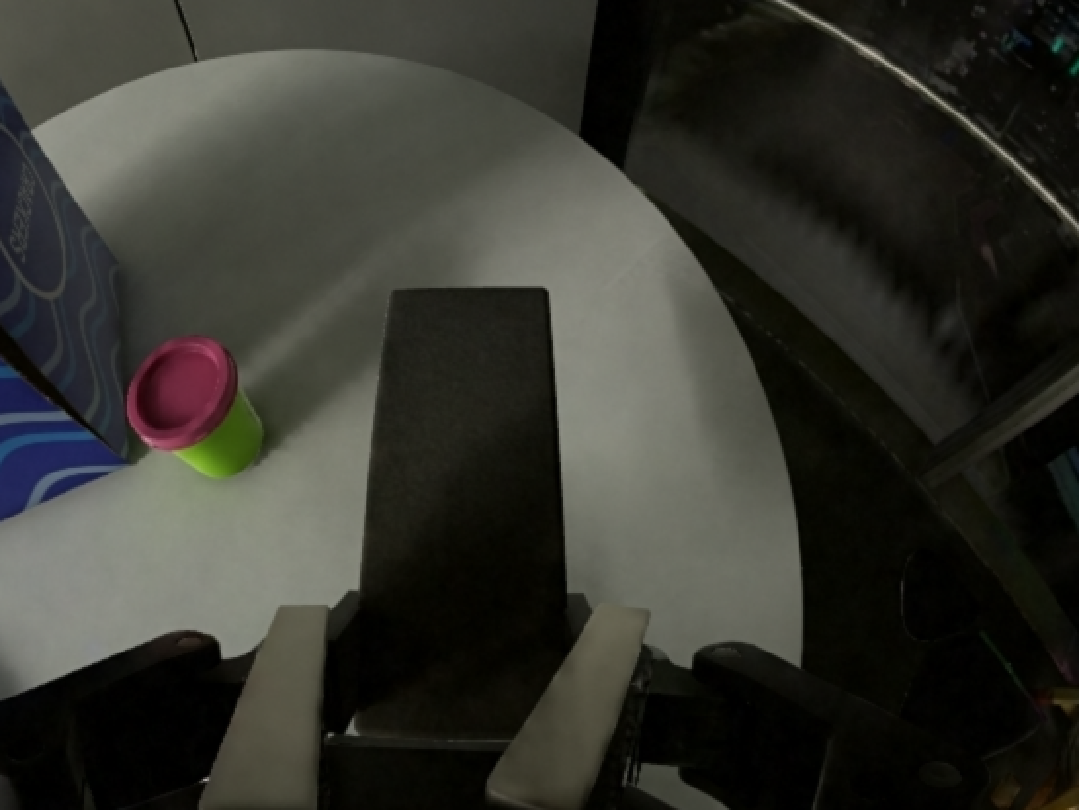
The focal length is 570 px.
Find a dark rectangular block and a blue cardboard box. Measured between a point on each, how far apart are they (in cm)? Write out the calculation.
Dark rectangular block: pixel (450, 460), depth: about 14.2 cm
Blue cardboard box: pixel (2, 366), depth: about 15.5 cm
Difference in the image plane: about 18.3 cm
Depth difference = 15.5 - 14.2 = 1.3 cm
Total distance = sqrt(difference in the image plane^2 + depth difference^2) = sqrt(18.3^2 + 1.3^2) = 18.3 cm
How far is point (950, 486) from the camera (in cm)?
139.9
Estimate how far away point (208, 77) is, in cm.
39.8
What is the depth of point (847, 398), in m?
1.507
